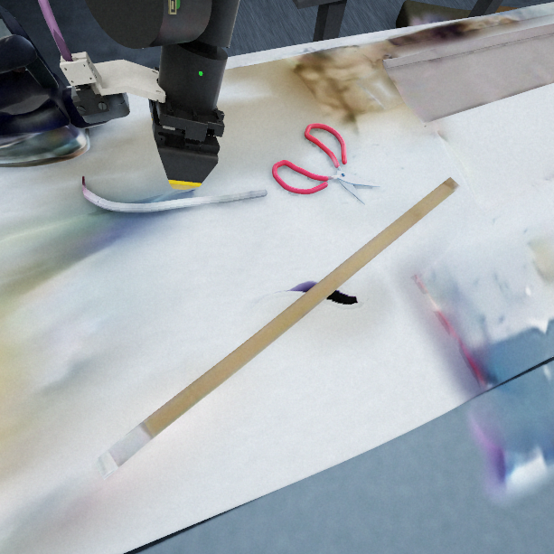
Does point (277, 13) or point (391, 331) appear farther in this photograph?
point (277, 13)

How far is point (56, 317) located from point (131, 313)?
91mm

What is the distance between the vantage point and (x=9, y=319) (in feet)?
1.224

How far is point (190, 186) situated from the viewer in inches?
13.03

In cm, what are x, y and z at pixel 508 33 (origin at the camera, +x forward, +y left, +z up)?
(59.6, -47.4, 49.8)

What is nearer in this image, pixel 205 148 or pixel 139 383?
pixel 205 148

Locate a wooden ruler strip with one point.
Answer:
(164, 417)

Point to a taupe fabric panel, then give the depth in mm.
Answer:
(493, 60), 573 mm

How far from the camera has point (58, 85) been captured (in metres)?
0.396

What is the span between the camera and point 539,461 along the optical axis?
371 millimetres

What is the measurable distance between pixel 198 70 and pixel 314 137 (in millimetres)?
262

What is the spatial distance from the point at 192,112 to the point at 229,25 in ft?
0.248

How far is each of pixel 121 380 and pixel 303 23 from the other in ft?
6.910

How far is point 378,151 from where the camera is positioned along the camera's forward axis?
1.606 feet

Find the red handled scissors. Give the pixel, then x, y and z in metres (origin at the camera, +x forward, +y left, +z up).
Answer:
[346, 183], at (0.461, -0.109, 0.146)

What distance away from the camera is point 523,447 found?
374 mm

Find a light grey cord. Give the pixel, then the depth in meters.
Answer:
(226, 200), 0.432 meters

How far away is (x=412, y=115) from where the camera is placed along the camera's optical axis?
518 millimetres

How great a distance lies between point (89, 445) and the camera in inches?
13.35

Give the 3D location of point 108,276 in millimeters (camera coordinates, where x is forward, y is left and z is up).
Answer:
(398, 225, 1)

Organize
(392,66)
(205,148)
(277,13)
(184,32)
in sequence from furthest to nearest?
(277,13), (392,66), (205,148), (184,32)
